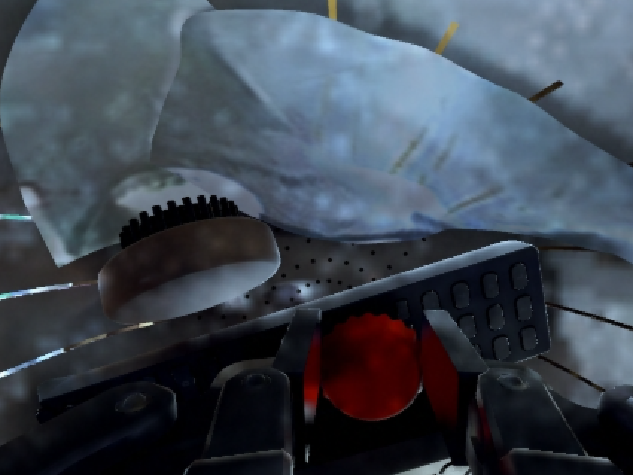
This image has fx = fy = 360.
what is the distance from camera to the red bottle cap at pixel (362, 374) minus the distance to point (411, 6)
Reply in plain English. Along the depth axis, the red bottle cap at pixel (362, 374) lies beyond point (411, 6) by 1.0 inches.
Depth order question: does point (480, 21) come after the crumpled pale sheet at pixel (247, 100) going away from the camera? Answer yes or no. No.
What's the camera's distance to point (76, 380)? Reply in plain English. The z-distance from the camera to point (76, 380) is 4.9 inches.
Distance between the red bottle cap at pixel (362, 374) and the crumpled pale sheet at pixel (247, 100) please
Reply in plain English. The distance from the red bottle cap at pixel (362, 374) to the crumpled pale sheet at pixel (247, 100) is 3.3 inches.
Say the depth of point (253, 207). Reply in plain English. The picture puts point (253, 207) at a depth of 5.6 inches.
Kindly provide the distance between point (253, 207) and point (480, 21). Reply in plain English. Measured point to point, point (253, 207) and point (480, 21) are 3.8 inches apart.
